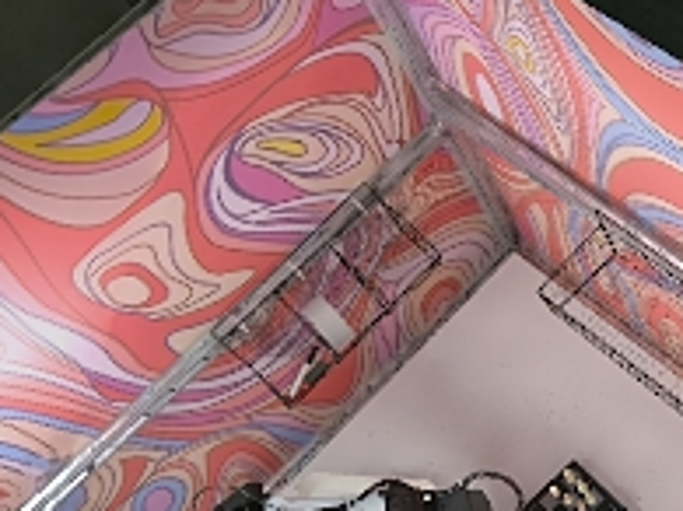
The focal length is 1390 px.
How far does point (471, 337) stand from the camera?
104.42 inches

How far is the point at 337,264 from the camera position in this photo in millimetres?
2460

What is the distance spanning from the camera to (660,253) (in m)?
2.06

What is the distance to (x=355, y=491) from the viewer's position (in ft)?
8.43

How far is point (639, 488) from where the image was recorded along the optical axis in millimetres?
2356
